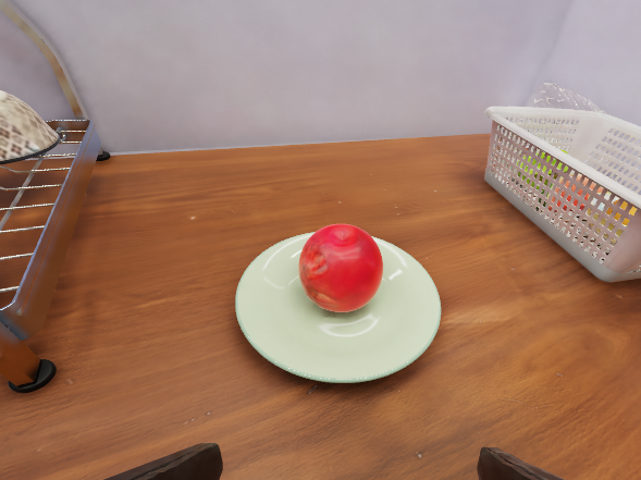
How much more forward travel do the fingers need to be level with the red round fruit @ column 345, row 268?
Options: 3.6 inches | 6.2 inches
6.2 inches
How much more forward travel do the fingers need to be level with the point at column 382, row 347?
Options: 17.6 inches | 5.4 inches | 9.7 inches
5.4 inches
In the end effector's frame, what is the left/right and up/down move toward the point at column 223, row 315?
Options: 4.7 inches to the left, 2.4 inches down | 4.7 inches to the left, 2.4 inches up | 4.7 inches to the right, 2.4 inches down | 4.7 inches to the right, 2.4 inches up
4.7 inches to the left, 2.4 inches down
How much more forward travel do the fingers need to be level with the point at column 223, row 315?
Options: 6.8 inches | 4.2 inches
6.8 inches
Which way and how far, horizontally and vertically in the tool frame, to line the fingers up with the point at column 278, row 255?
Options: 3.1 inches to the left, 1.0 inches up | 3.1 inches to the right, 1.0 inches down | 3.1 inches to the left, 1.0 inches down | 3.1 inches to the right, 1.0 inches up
3.1 inches to the left, 1.0 inches down
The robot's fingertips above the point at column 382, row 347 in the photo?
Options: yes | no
no
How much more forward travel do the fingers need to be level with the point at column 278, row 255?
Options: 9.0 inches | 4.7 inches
9.0 inches
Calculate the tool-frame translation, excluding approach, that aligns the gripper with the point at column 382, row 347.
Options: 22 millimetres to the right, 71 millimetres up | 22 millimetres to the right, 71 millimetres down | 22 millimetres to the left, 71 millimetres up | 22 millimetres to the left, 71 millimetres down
22 millimetres to the right, 71 millimetres down
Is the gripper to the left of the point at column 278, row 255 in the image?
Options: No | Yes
No
